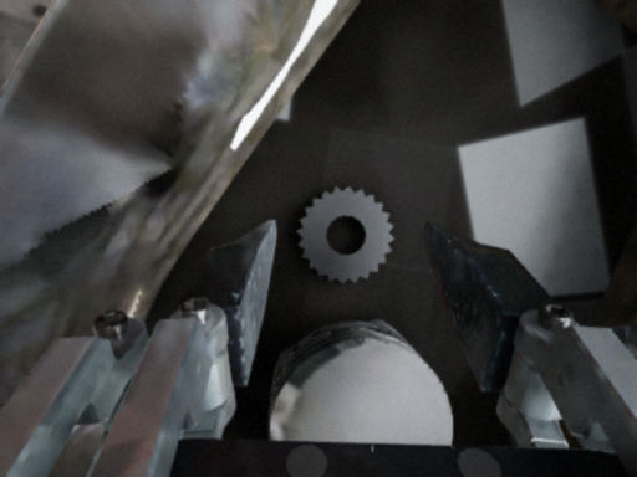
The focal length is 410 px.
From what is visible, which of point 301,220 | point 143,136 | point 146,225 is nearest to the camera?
point 143,136

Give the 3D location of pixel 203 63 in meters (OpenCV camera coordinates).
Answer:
(-0.034, -0.051, 0.120)

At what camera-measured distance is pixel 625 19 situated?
17.6 centimetres

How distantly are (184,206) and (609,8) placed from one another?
0.642 feet

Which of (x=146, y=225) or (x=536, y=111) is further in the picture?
(x=536, y=111)

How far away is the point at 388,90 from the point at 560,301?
4.66 inches

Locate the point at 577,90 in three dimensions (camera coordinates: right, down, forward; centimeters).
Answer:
(11.2, -6.4, 17.7)

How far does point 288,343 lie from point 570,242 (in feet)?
0.43

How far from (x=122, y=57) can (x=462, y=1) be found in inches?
5.67

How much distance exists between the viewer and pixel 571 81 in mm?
177

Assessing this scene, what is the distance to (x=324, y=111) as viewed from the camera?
0.17 metres

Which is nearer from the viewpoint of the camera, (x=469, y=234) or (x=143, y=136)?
(x=143, y=136)

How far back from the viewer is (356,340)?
135mm

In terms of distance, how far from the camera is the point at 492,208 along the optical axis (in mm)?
176

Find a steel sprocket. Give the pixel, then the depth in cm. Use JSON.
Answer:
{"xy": [371, 216], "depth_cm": 16.5}

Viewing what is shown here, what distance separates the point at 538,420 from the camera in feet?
0.24

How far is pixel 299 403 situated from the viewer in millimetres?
135

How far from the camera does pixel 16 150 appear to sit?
0.08 m
